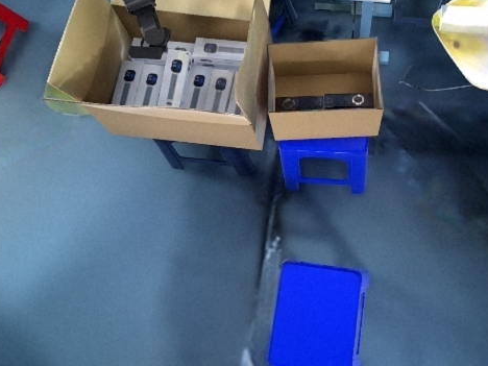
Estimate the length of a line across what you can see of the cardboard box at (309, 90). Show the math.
True size ≈ 34.6 cm
Endpoints: (268, 93), (381, 85)
Size in the image = sqrt((381 - 268)^2 + (93 - 85)^2) = 113 px
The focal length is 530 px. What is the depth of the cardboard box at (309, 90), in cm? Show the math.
Distance from the camera = focal length * true size / size in the image = 530 * 34.6 / 113 = 162.3 cm
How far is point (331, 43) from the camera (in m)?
1.61
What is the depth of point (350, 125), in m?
1.65
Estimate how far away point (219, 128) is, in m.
1.65
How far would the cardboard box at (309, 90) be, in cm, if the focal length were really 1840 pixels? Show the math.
Distance from the camera = focal length * true size / size in the image = 1840 * 34.6 / 113 = 563.4 cm
